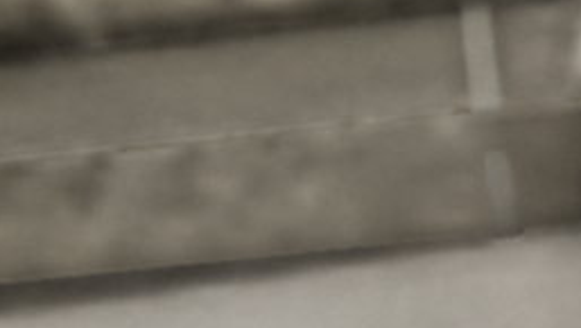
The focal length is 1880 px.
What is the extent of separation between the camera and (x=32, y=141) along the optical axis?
21.5 centimetres

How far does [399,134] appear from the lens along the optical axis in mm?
208

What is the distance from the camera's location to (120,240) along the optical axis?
8.74 inches

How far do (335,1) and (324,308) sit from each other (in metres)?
0.04

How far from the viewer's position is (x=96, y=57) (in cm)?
22.5

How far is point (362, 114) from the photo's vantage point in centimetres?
20.8

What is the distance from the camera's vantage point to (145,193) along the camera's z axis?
0.708 ft

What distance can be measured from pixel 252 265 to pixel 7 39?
1.58 inches

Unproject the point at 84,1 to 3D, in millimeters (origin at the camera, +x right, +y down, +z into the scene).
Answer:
(-24, -19, 223)

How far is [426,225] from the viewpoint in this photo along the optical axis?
219 millimetres

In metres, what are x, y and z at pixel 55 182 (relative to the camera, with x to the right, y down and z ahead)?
(-0.027, 0.002, 0.215)

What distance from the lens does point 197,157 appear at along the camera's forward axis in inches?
8.32

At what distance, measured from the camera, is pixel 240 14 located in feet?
0.73

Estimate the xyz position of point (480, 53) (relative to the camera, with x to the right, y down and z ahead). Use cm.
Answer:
(2.2, -1.3, 21.2)
